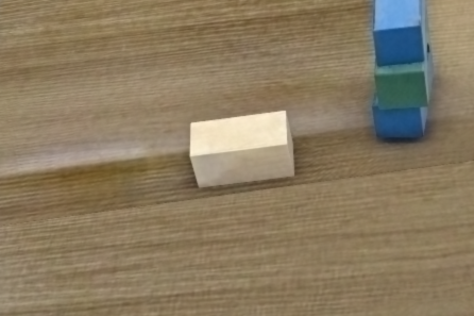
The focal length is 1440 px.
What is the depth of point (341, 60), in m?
0.963
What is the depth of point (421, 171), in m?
0.692
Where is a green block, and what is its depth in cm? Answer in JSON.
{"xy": [396, 90], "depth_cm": 86.5}
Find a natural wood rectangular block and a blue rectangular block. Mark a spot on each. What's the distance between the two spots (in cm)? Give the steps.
Natural wood rectangular block: pixel (231, 140), depth ~ 88.5 cm
Blue rectangular block: pixel (389, 6), depth ~ 85.5 cm
Difference in the image plane ~ 12.5 cm
Depth difference = 88.5 - 85.5 = 3.0 cm
Total distance = sqrt(difference in the image plane**2 + depth difference**2) = sqrt(12.5**2 + 3.0**2) = 12.9 cm
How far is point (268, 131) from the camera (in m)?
0.884
